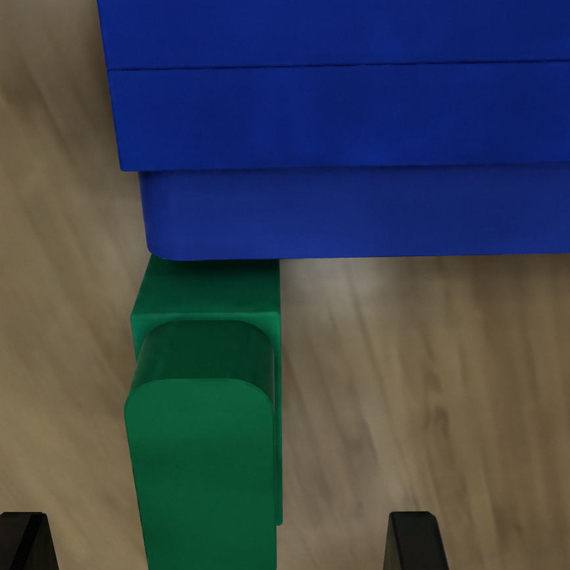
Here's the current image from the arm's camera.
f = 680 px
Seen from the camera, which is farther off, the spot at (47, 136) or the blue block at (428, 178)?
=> The spot at (47, 136).
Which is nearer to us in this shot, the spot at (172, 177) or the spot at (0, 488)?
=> The spot at (172, 177).
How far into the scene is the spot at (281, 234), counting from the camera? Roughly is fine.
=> Approx. 14 cm.
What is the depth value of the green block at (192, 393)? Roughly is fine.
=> Approx. 12 cm.
